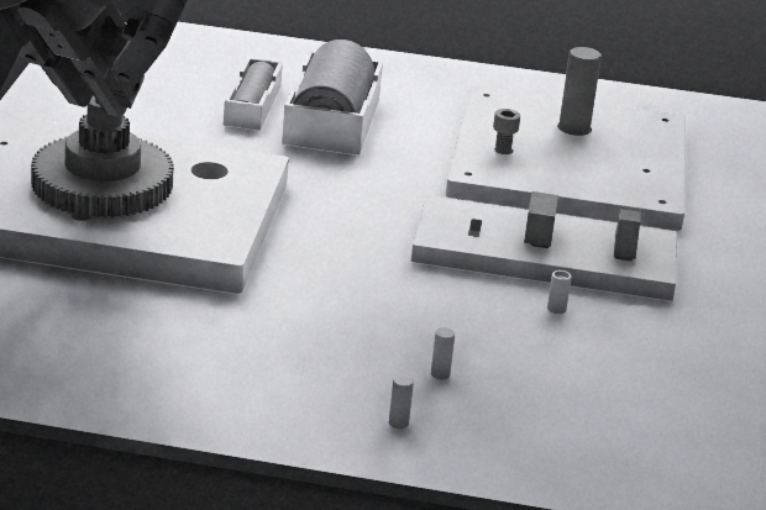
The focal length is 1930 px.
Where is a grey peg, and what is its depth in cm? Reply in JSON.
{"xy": [581, 98], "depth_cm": 93.5}
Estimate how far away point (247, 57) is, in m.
0.99
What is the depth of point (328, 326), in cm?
78.8
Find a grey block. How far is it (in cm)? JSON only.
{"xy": [541, 226], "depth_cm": 83.6}
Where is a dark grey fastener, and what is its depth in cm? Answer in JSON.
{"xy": [505, 131], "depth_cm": 91.3}
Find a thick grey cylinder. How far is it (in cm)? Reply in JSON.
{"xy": [337, 64], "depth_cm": 94.2}
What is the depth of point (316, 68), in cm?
94.1
